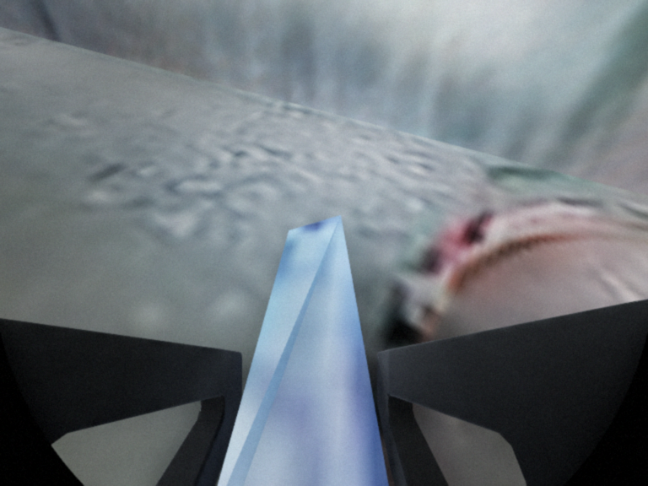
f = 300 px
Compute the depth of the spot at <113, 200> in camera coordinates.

153 millimetres

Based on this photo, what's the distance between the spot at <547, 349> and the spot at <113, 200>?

182 millimetres

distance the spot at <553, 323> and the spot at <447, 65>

216 millimetres

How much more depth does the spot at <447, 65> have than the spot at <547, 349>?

169 millimetres

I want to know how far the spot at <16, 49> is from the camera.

266 millimetres

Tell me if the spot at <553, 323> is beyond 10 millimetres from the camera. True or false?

True

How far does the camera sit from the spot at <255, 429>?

62 millimetres

